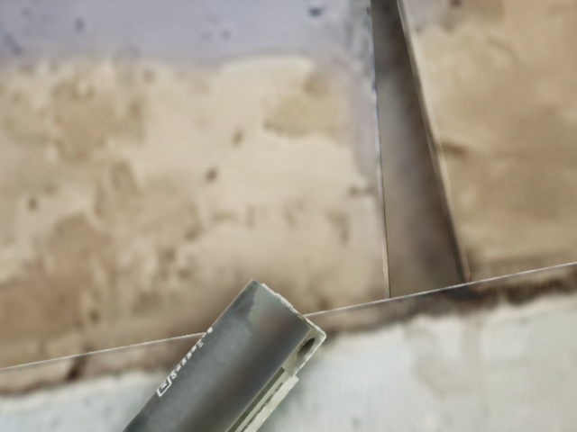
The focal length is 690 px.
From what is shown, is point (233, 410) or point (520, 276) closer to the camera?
point (233, 410)

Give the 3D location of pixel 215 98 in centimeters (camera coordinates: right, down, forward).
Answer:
(-3.7, -5.9, 34.6)

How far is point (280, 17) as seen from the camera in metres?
0.35

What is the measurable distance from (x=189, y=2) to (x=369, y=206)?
13.9cm

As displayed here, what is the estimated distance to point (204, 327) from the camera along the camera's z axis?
1.076 feet

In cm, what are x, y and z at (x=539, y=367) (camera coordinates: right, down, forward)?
(11.4, 6.9, 31.5)

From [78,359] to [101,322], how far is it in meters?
0.02

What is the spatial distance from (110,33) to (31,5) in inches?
1.75

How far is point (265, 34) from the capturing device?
352mm

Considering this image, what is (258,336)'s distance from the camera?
0.28m

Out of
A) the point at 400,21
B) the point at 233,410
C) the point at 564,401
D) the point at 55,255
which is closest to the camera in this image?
the point at 233,410

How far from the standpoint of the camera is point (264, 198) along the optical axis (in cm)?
33.8

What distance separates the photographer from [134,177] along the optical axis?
13.41 inches

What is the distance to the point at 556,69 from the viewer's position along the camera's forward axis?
0.35m

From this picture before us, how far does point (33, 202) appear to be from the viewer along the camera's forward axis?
339mm

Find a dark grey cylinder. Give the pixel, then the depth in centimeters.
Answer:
[241,380], 28.4 centimeters

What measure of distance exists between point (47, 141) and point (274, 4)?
0.439 ft

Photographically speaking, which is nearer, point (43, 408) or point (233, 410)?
point (233, 410)
